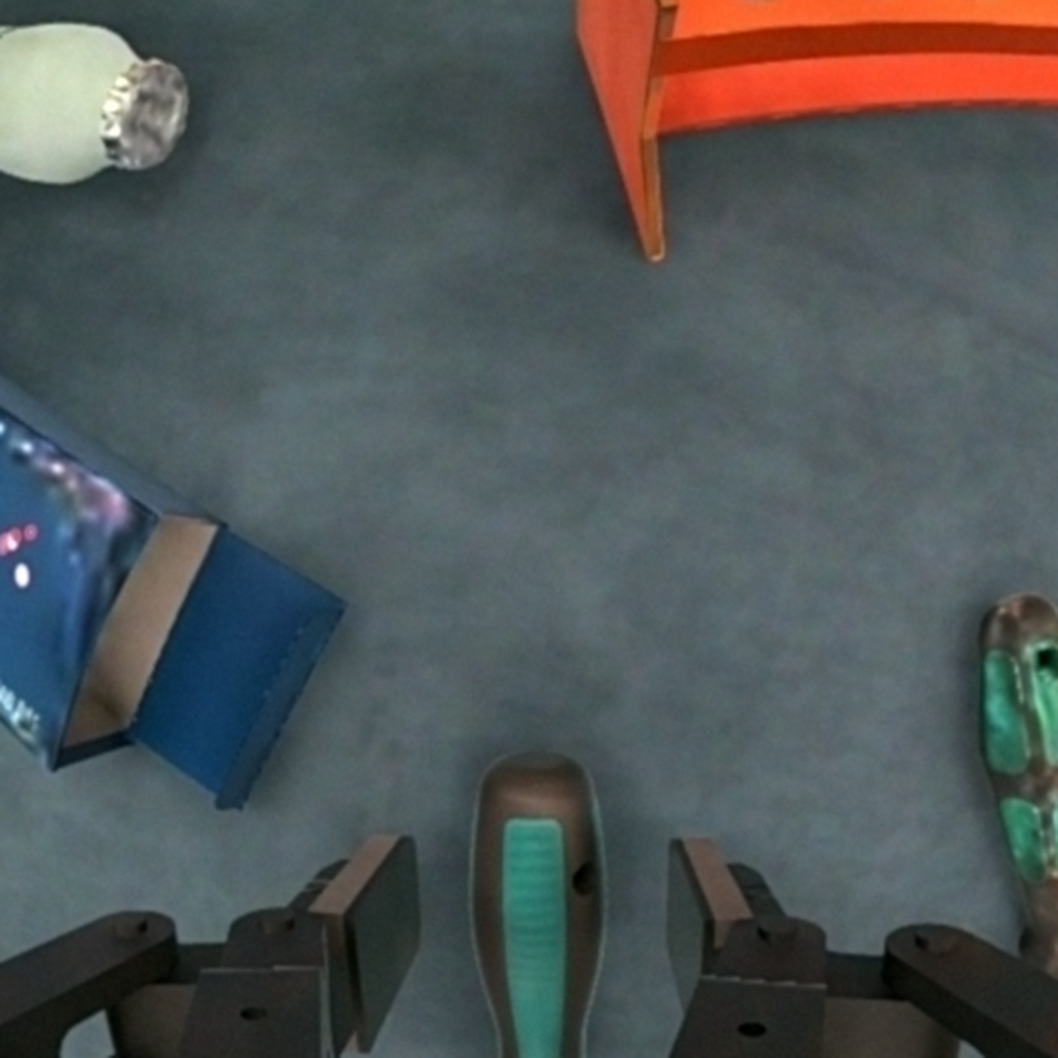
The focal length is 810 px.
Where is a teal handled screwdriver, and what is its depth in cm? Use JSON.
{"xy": [542, 834], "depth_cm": 13.0}
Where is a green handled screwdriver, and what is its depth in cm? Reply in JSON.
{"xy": [1025, 644], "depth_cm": 13.4}
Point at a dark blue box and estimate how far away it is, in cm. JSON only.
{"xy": [228, 653], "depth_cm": 14.9}
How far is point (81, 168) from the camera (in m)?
0.13
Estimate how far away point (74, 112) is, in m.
0.12
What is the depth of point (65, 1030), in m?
0.07
